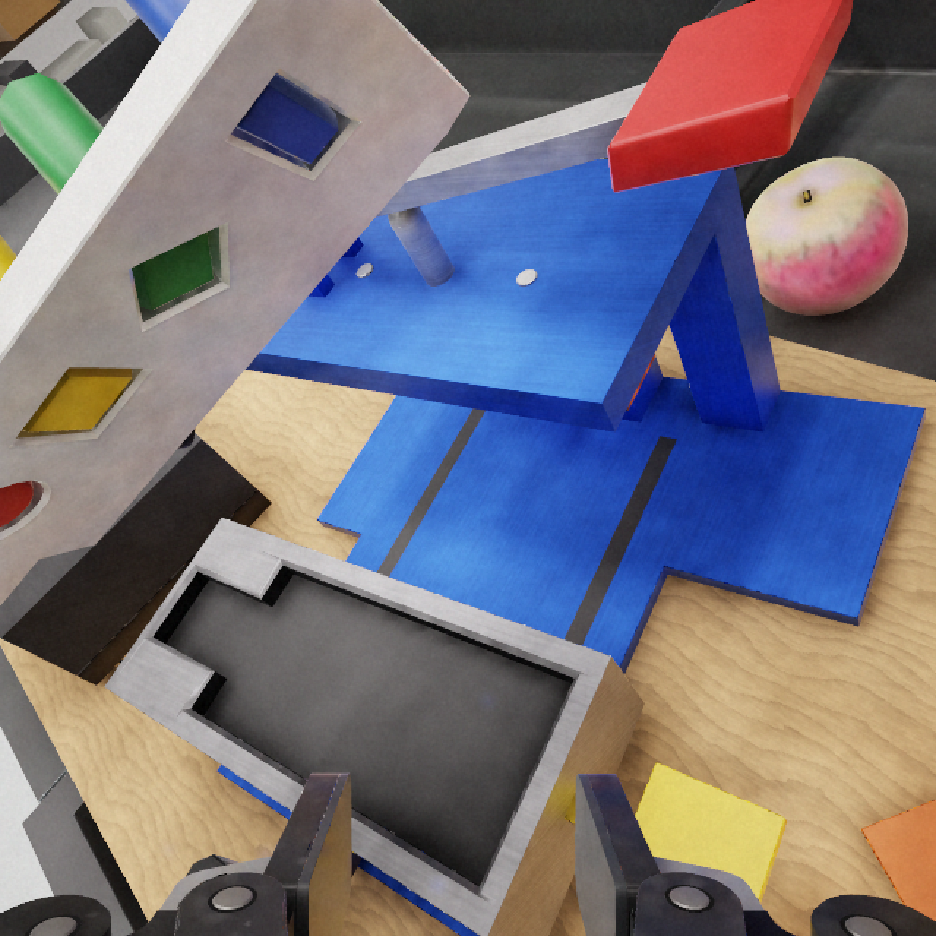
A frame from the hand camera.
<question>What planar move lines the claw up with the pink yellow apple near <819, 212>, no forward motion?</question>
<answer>Right by 182 millimeters and up by 186 millimeters</answer>
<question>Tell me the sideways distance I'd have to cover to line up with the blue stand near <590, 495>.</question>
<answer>Right by 53 millimeters</answer>
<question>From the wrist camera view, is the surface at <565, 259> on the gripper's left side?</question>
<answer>No</answer>
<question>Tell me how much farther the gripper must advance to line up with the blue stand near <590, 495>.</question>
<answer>199 millimeters</answer>
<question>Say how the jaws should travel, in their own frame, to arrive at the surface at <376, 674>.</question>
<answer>Left by 33 millimeters, down by 18 millimeters and forward by 151 millimeters</answer>
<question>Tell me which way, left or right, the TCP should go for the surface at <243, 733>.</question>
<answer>Left</answer>
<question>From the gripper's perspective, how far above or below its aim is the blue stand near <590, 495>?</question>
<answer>Up by 45 millimeters</answer>
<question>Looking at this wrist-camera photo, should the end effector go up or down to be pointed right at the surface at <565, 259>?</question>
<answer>Up</answer>
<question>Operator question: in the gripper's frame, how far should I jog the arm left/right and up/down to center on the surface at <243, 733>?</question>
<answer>Left by 84 millimeters and down by 43 millimeters</answer>
